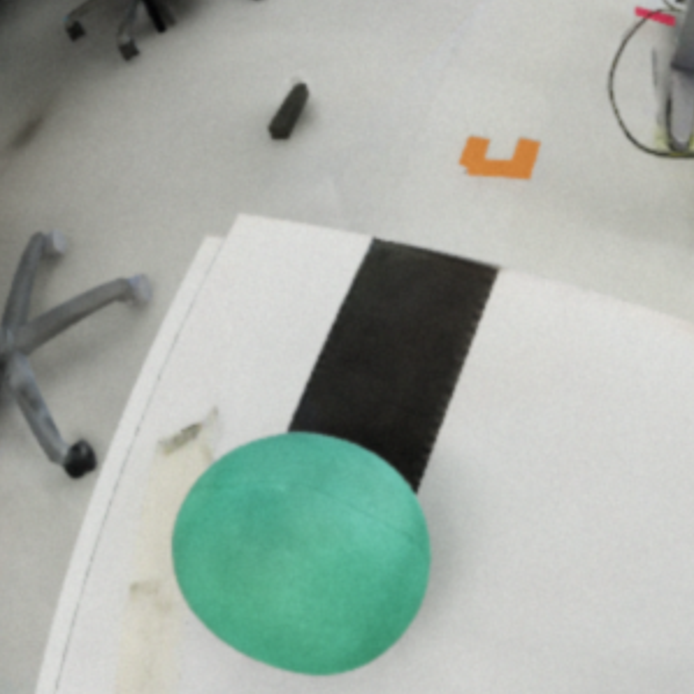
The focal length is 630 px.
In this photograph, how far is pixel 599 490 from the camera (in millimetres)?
181

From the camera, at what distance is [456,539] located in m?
0.18

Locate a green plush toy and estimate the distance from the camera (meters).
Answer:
(337, 558), 0.134 meters

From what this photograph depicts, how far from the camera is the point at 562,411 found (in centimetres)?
19.5

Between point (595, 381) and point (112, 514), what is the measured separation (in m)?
0.17

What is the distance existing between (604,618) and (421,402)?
91 mm

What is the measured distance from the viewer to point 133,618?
0.19 m

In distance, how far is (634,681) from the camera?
15.4cm

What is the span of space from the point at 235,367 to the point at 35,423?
1.07 m

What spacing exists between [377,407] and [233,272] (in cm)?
8.2

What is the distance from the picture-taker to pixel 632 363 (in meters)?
0.20

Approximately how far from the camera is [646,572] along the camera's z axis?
0.17m

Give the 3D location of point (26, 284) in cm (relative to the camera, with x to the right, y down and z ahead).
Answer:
(-71.6, -17.0, 129.8)

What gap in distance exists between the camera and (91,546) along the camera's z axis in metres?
0.21

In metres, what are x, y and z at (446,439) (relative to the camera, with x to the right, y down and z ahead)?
(0.032, 0.030, 0.198)
